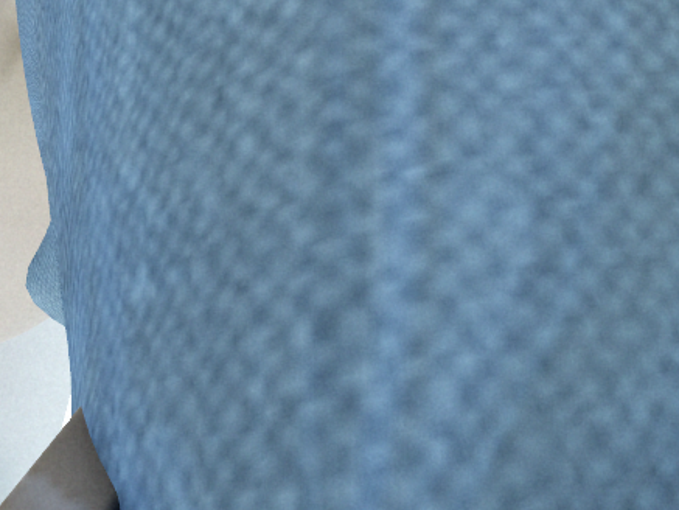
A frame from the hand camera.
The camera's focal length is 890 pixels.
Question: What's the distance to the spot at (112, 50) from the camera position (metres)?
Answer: About 0.063 m

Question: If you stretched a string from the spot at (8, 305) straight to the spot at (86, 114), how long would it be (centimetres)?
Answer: About 56.2 cm

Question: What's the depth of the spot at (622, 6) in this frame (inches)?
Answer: About 1.9 in

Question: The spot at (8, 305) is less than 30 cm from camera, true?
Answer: Nope

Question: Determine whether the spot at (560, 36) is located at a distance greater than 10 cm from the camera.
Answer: Nope

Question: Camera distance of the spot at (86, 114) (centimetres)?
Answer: About 6.5 cm

